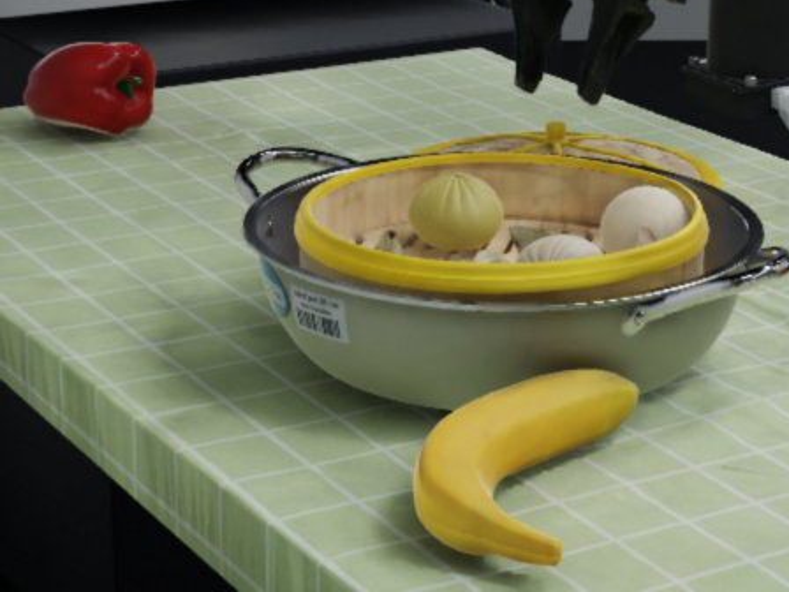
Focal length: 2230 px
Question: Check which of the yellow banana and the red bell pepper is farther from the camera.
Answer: The red bell pepper.

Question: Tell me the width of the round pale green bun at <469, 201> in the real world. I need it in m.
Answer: Roughly 0.05m.

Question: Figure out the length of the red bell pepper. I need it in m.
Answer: Roughly 0.09m.

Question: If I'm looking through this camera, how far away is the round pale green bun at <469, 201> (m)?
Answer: Roughly 1.22m.

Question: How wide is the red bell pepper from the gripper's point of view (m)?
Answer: Roughly 0.06m.

